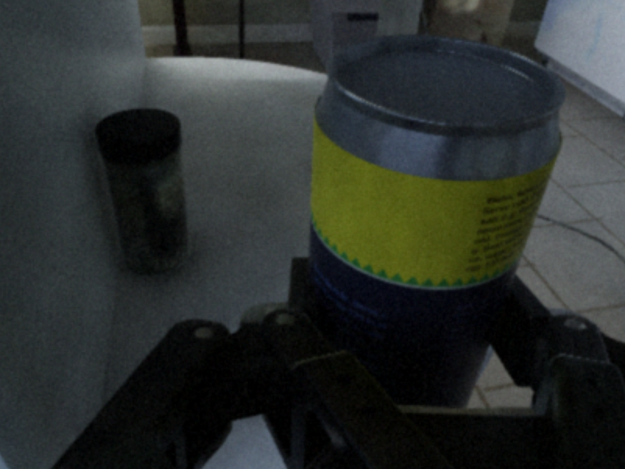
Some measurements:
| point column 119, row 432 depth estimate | 8.6 cm |
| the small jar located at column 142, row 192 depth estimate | 27.8 cm |
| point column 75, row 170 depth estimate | 23.7 cm |
